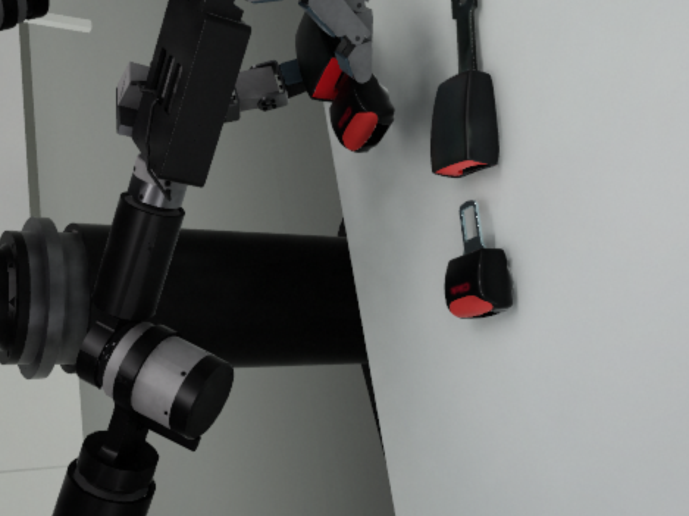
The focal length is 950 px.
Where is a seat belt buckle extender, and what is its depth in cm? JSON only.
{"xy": [485, 277], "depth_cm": 68.9}
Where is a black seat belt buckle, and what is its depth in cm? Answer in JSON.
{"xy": [473, 112], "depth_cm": 70.8}
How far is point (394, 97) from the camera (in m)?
0.843
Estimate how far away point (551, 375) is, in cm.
66.5
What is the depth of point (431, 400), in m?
0.783
